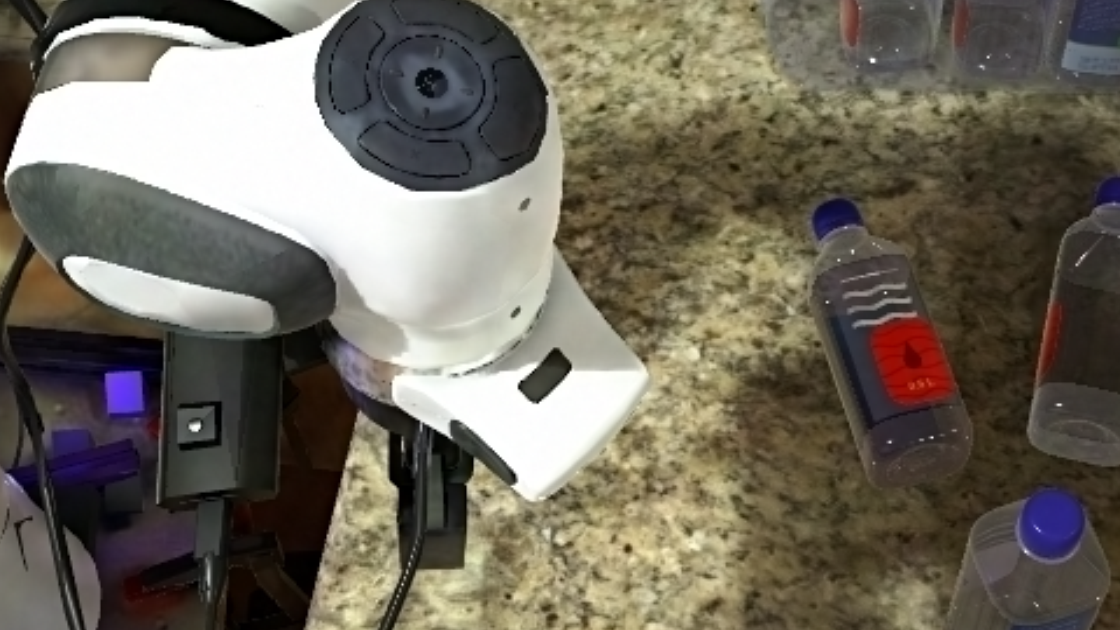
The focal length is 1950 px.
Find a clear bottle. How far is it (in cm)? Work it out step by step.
Position in the image: (1034, 612)
Edges: (957, 581), (1089, 629)
Size in pixels = sqrt((1089 - 957)^2 + (629 - 581)^2) = 140 px
Real size: about 7.0 cm
Depth = focal length * real size / size in pixels = 1950 * 7.0 / 140 = 97.5 cm
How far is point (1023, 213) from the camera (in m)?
1.236
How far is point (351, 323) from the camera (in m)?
0.670
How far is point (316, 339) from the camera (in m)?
0.728
